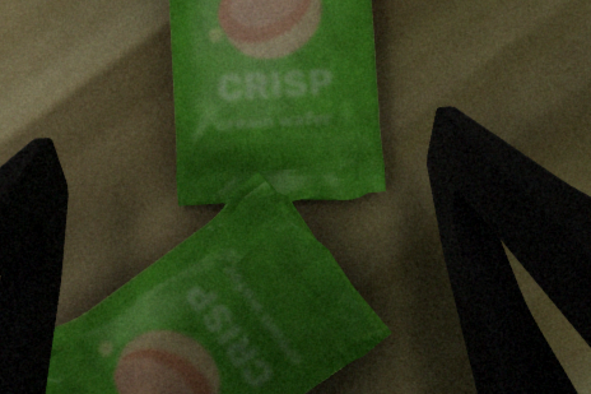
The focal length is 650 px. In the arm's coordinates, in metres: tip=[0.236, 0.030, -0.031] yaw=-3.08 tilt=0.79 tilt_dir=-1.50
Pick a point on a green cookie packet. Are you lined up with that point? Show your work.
Green cookie packet: pixel (242, 33)
Spot straight below the gripper: (249, 151)
Gap right in the picture ≈ 0.000 m
Gap up in the picture ≈ 0.028 m
Picture right, in the arm's axes = (cos(yaw), sin(yaw)) = (cos(-3.08), sin(-3.08)) = (-0.998, -0.062)
Picture up, in the arm's axes = (-sin(yaw), cos(yaw)) = (0.062, -0.998)
Move = gap right * picture right + gap up * picture up = 0.000 * (-0.998, -0.062) + 0.028 * (0.062, -0.998) = (0.002, -0.028) m
New position = tip + move = (0.236, 0.030) + (0.002, -0.028) = (0.238, 0.002) m
Distance to move = sqrt(0.002^2 + (-0.028)^2) = 0.028 m
Lined up (within 0.02 m)? 0.028 >= 0.02, so no
